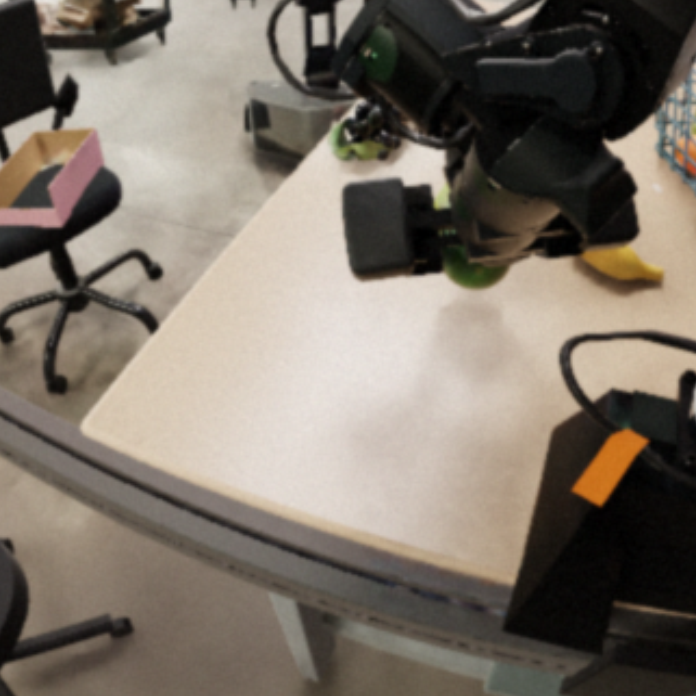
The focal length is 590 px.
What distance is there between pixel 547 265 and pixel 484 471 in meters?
0.23

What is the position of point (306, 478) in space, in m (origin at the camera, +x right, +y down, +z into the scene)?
(-0.026, 0.083, 0.371)

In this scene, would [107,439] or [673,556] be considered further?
[107,439]

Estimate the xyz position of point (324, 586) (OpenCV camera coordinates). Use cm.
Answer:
(-1.4, 13.9, 32.6)

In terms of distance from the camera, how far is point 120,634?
3.701 ft

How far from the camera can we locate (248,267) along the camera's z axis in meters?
0.51

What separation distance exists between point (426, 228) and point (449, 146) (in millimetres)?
63

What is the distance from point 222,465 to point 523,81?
29.2 centimetres

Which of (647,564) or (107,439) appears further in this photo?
(107,439)

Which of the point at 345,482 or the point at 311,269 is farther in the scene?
the point at 311,269

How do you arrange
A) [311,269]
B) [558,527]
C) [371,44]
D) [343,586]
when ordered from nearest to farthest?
[371,44], [558,527], [343,586], [311,269]

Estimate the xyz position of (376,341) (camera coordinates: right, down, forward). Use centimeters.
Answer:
(2.1, -0.5, 45.1)

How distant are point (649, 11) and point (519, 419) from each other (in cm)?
29.3

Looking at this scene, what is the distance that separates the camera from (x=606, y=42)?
165 millimetres

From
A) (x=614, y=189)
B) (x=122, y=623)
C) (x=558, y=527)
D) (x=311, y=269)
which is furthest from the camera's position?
(x=122, y=623)

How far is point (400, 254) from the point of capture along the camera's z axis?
1.124ft

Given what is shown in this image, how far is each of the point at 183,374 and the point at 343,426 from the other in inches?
4.96

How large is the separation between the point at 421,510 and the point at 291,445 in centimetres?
9.5

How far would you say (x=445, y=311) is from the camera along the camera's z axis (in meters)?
0.47

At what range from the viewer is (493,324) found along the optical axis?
46.2 cm

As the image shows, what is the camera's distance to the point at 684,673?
24.3 centimetres

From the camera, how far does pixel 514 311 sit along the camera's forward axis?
0.47m

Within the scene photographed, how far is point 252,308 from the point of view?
0.47 meters
